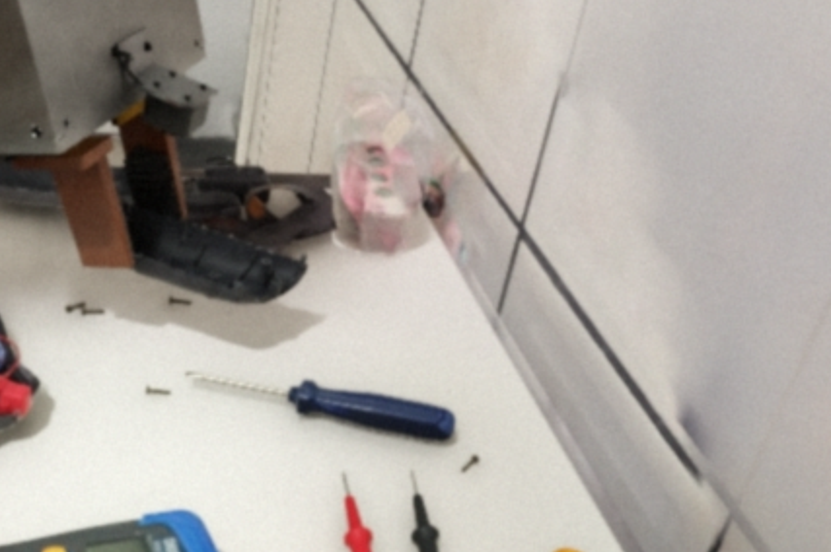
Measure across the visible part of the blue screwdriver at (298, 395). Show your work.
Actual span ≈ 13.5 cm
Edges: (187, 373), (455, 426)
Span in pixels = √((455 - 187)² + (426 - 373)²) = 273 px
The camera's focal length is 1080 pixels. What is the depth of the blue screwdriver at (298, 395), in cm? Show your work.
Depth = focal length · actual span / span in pixels = 1080 · 13.5 / 273 = 53.4 cm
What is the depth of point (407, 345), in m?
0.602
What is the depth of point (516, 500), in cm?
50.8
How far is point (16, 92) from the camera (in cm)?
44.2
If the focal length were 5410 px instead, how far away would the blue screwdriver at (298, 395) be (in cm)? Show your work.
Depth = focal length · actual span / span in pixels = 5410 · 13.5 / 273 = 267.5 cm
